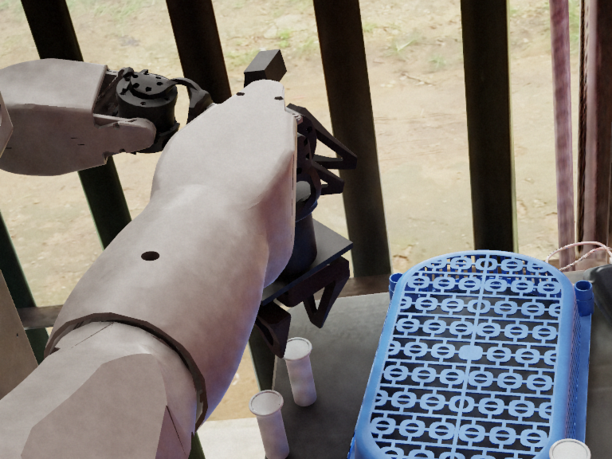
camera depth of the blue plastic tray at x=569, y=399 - 91.7 cm
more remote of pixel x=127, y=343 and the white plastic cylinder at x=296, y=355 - the white plastic cylinder at x=296, y=355
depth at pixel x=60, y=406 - 46.3 cm
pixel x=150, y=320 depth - 55.3 cm
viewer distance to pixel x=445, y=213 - 294.6 cm
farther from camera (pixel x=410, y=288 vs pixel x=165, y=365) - pixel x=410, y=288
